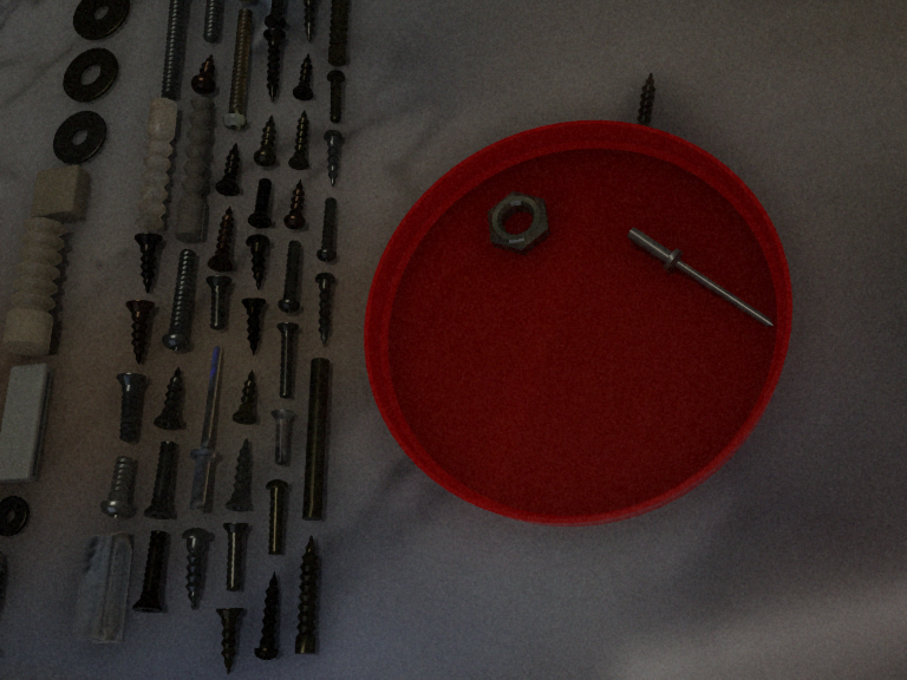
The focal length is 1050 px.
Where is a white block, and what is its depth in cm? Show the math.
Position in the image: (20, 439)
Edge pixels: (14, 482), (32, 363)
Size in pixels = sqrt((32 - 14)^2 + (482 - 363)^2) = 120 px
Actual size ≈ 3.5 cm
Distance from the camera = focal length * actual size / size in pixels = 1050 * 3.5 / 120 = 30.6 cm
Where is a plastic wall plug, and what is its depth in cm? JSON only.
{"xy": [155, 196], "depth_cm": 30.9}
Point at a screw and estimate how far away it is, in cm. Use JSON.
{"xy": [289, 281], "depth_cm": 28.7}
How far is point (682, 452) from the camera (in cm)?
24.3
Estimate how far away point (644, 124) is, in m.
0.272
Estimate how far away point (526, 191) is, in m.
0.279
